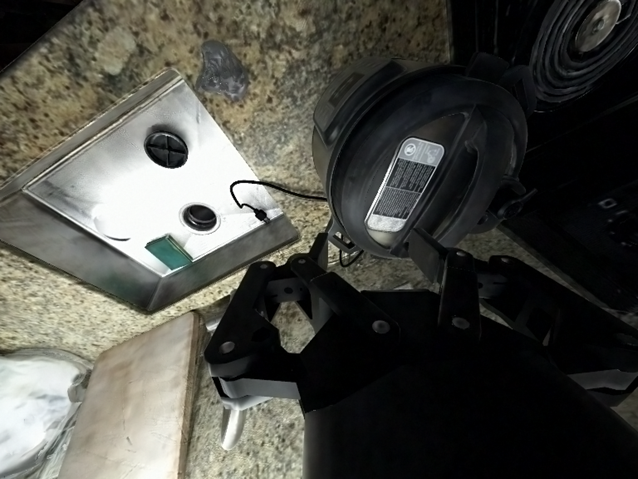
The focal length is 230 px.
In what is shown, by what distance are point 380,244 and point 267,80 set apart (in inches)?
12.02

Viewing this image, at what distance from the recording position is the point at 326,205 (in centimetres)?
52.4

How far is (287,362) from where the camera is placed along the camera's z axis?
78mm

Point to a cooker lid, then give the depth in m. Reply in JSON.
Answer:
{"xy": [439, 166], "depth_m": 0.238}

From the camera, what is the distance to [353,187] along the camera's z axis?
0.805 feet

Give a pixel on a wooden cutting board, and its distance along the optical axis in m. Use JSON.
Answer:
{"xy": [117, 422], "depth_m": 0.565}

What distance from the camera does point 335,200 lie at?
28.7 cm

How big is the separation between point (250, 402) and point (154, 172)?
0.65 metres

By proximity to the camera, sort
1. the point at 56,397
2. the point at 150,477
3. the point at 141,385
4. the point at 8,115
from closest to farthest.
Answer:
the point at 8,115, the point at 150,477, the point at 141,385, the point at 56,397

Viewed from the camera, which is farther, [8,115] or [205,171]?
[205,171]

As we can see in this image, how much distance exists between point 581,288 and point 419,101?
0.40 metres

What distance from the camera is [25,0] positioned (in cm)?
37.4

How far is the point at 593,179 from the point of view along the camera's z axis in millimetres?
394

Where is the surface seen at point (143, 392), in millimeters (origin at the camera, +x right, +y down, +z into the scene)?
(-445, 386, 583)

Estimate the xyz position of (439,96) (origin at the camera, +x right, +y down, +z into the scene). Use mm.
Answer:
(106, -126, 203)

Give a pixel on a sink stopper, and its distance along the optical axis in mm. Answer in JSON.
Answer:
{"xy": [157, 147], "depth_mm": 507}

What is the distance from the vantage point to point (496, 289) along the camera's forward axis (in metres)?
0.12

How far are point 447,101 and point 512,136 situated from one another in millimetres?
66

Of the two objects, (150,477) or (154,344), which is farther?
(154,344)

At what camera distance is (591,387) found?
74mm

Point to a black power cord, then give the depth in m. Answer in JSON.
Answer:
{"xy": [258, 215], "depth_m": 0.665}
